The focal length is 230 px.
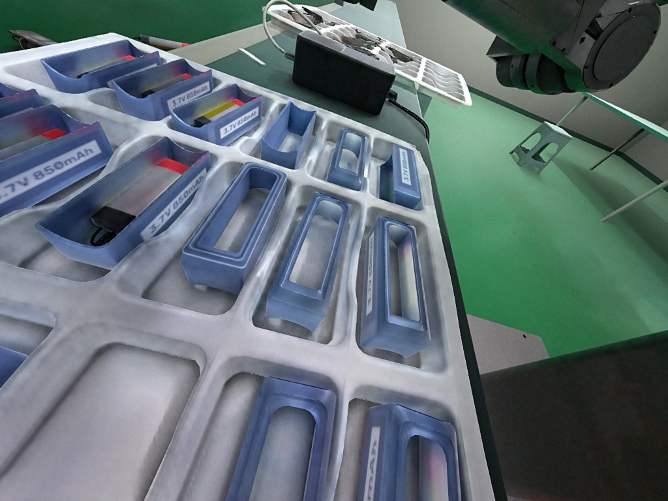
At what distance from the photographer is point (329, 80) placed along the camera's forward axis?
30.2 centimetres

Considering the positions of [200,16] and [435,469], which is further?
[200,16]

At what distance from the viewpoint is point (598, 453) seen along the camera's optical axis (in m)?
0.23

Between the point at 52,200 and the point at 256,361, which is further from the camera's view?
the point at 52,200

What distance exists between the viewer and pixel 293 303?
0.318 ft

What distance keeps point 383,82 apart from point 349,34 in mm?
401

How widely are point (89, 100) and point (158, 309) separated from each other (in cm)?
16.1

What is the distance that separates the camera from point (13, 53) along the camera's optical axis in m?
0.15

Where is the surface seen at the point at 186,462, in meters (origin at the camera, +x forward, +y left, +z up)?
(0.071, 0.046, -0.066)

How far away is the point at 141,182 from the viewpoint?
120 mm

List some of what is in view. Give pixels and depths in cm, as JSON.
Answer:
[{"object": "empty housing", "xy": [392, 441], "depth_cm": 7.7}, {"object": "blue housing", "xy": [287, 119], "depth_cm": 21.7}]

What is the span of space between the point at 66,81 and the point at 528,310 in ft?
5.78

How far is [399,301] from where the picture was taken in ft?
0.46

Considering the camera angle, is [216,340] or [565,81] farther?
[565,81]

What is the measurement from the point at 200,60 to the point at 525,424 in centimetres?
61.7

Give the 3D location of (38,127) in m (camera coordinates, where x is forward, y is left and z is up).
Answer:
(0.121, 0.157, 0.065)

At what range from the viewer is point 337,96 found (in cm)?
31.4

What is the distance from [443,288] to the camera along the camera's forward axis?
0.13m
